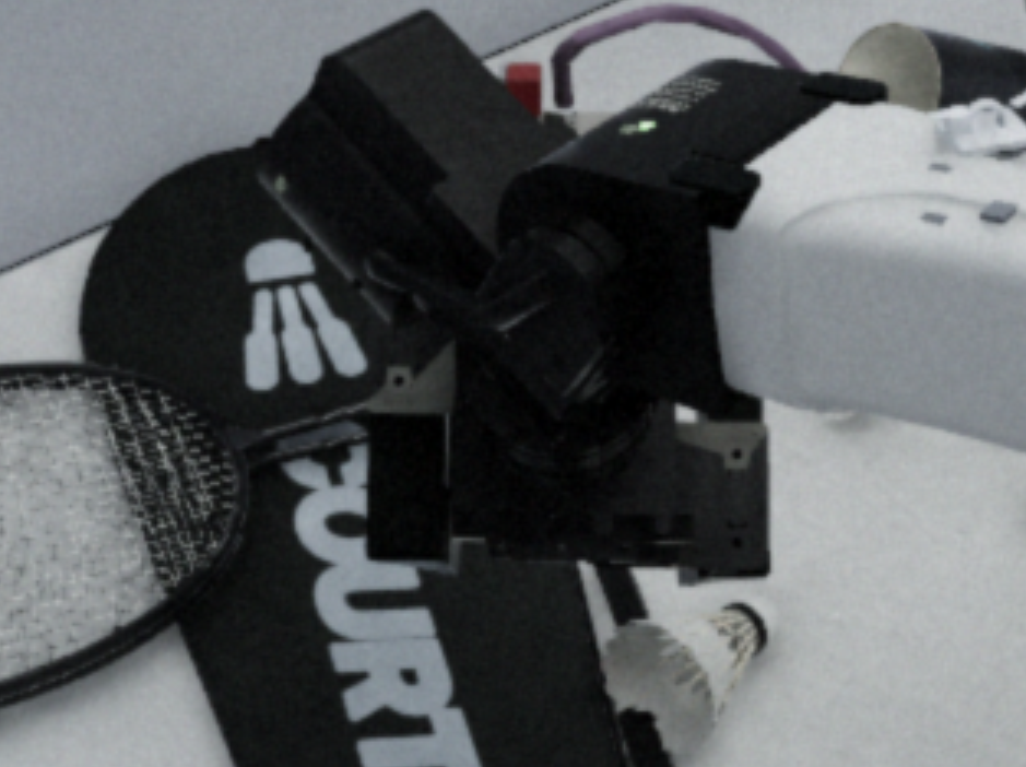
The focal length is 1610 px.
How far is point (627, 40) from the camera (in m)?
1.158
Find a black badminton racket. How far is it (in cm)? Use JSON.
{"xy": [237, 440], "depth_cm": 80.3}
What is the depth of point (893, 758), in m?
0.730
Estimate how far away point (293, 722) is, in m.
0.708
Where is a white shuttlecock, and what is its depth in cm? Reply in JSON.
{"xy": [690, 712], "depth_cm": 73.4}
